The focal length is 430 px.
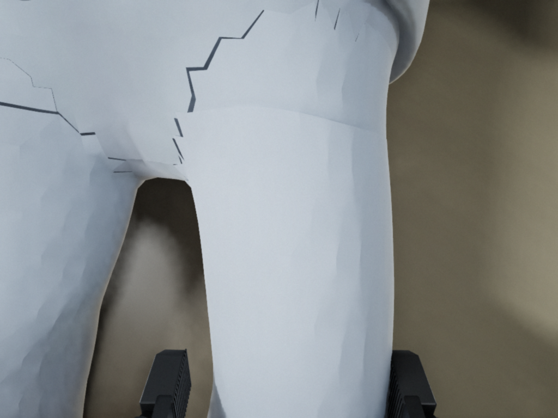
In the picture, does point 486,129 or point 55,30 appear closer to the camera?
point 55,30

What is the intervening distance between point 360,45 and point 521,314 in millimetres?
132

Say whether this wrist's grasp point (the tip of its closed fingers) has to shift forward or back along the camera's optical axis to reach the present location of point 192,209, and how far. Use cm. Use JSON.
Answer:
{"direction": "forward", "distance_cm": 6.6}

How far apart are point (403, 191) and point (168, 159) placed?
9.9 cm

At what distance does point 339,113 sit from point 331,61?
1.1 cm

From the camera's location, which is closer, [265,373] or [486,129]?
[265,373]

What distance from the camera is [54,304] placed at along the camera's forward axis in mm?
144

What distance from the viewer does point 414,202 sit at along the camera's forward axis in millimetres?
176

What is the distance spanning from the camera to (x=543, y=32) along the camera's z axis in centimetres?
16.6

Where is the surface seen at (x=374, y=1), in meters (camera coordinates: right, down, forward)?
(0.021, -0.045, 0.093)

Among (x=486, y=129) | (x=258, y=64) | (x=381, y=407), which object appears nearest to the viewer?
(x=258, y=64)

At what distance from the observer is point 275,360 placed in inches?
3.97

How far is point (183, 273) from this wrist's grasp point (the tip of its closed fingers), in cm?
8.3

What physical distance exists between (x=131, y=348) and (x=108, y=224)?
0.273ft

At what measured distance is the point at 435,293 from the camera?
0.572 ft

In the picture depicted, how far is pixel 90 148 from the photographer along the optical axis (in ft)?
0.426

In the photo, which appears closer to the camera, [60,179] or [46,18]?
[46,18]

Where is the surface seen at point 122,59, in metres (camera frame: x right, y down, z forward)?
(-0.039, -0.037, 0.106)

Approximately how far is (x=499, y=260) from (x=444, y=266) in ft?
0.068

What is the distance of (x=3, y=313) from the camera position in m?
0.140

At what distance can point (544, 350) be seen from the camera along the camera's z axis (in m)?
0.166

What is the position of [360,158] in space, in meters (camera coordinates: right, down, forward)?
(0.018, -0.011, 0.096)

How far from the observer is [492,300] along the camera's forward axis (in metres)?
0.170

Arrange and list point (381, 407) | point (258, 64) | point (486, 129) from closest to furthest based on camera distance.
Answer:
point (258, 64) < point (381, 407) < point (486, 129)

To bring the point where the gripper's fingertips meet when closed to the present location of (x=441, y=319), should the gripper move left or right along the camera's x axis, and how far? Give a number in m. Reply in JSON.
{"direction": "right", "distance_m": 0.064}

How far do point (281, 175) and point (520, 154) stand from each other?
4.77 inches

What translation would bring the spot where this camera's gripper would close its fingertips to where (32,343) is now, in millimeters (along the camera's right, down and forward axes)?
(-87, -1, 17)
